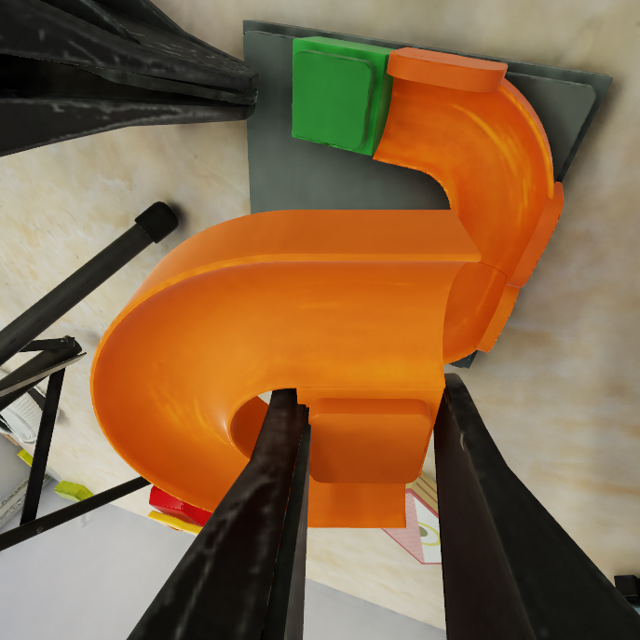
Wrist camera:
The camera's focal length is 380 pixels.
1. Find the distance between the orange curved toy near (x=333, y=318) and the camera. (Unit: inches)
Close to 3.2 inches.
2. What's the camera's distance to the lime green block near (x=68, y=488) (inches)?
The camera is 30.4 inches from the lime green block near (x=68, y=488).
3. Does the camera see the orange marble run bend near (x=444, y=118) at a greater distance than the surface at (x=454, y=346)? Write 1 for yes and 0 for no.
0
